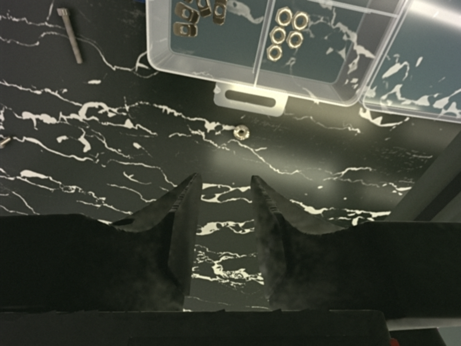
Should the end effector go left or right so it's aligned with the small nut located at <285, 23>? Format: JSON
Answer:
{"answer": "right"}
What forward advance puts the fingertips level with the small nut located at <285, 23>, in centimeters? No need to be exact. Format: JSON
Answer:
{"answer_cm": 9}
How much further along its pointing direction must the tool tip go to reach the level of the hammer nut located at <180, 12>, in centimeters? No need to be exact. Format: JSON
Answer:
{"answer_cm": 9}
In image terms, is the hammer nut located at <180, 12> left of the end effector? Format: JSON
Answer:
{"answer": true}
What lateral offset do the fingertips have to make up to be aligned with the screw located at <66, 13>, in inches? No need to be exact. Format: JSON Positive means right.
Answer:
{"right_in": -4}
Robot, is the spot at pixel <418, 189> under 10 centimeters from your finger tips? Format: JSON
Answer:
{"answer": false}
